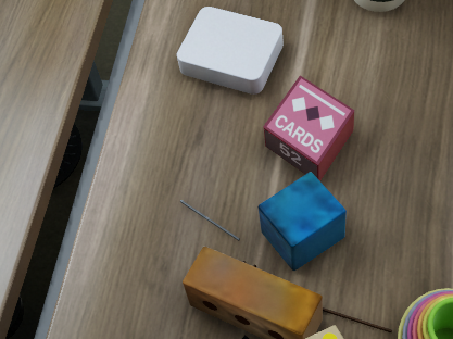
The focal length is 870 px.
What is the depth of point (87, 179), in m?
0.854
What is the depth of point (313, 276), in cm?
76.1
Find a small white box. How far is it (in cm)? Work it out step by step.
Position in the image: (250, 58)
Edge pixels: (185, 36), (275, 62)
Apparent span = sqrt((275 - 185)^2 + (62 - 36)^2) = 94 px
Physical span ≈ 9.6 cm
Distance = focal length * physical span / apparent span = 870 * 9.6 / 94 = 88.9 cm
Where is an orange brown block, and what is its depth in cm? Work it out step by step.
Position in the image: (259, 294)
Edge pixels: (188, 270), (318, 328)
Apparent span = sqrt((318 - 188)^2 + (328 - 270)^2) = 142 px
Physical span ≈ 11.6 cm
Distance = focal length * physical span / apparent span = 870 * 11.6 / 142 = 71.1 cm
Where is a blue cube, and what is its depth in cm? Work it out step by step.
Position in the image: (299, 218)
Edge pixels: (282, 189), (323, 250)
Apparent span = sqrt((323 - 282)^2 + (250 - 189)^2) = 73 px
Physical span ≈ 6.7 cm
Distance = focal length * physical span / apparent span = 870 * 6.7 / 73 = 79.8 cm
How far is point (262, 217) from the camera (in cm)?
75.7
